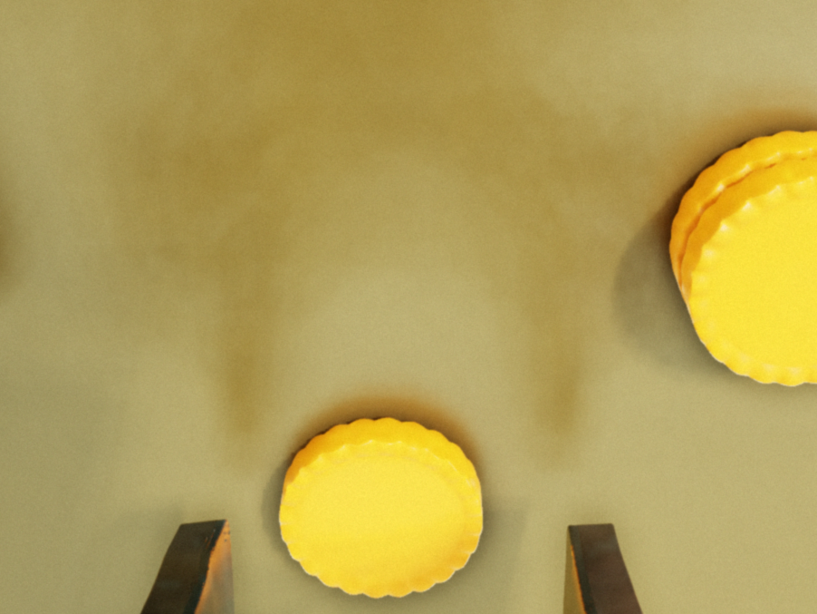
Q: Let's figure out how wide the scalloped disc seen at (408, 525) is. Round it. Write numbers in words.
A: three centimetres
